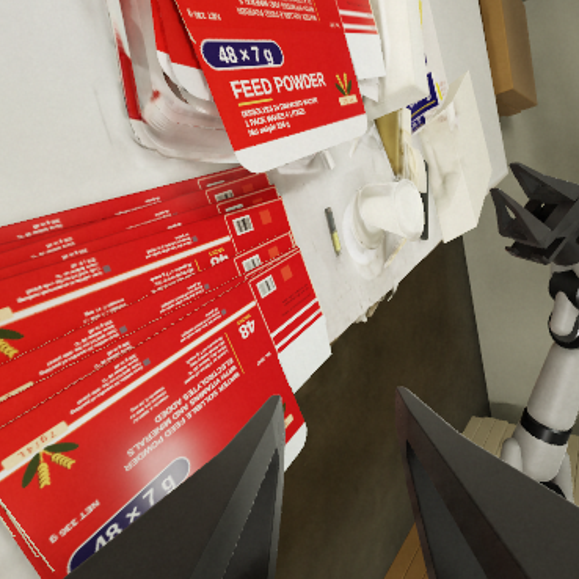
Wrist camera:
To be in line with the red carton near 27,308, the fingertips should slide 20cm left.
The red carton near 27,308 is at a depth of 24cm.
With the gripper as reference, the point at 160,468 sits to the left.
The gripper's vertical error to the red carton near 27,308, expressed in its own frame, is 3cm down.
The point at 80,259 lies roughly 25cm from the fingertips.
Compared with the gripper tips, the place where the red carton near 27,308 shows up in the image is higher.
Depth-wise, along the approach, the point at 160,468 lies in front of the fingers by 13cm.
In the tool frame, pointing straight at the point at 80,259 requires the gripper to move down.
